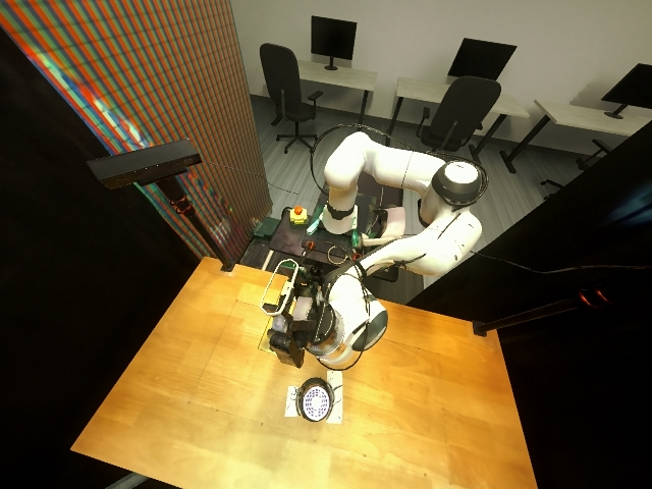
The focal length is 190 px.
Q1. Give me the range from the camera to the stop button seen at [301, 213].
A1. 934 mm

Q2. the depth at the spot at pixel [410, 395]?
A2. 605 mm

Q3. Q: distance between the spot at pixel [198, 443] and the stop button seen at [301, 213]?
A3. 826 mm

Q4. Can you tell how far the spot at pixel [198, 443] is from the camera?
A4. 515 mm

